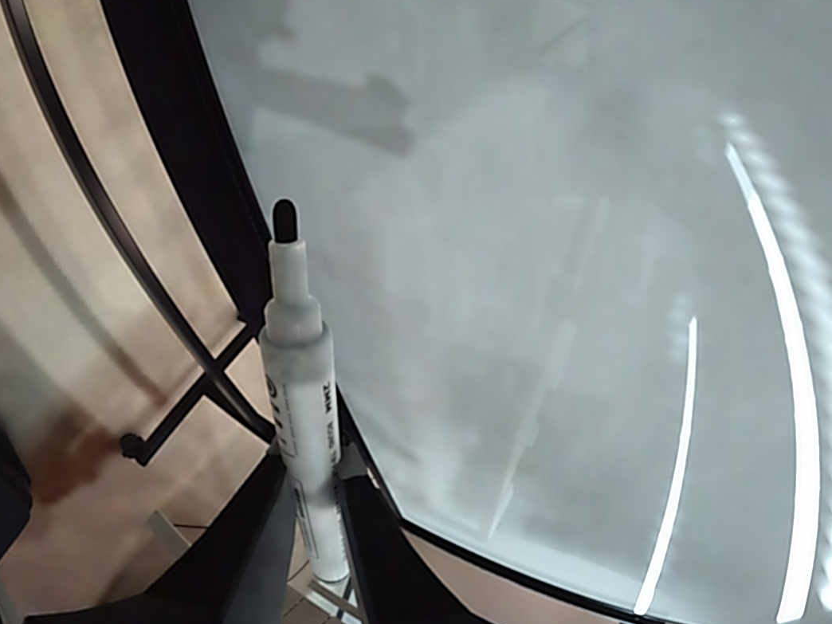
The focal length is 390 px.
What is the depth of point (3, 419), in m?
0.504
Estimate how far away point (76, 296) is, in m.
0.628
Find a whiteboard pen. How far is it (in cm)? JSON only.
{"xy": [305, 450], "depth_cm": 8.2}
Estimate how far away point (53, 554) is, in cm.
59.5
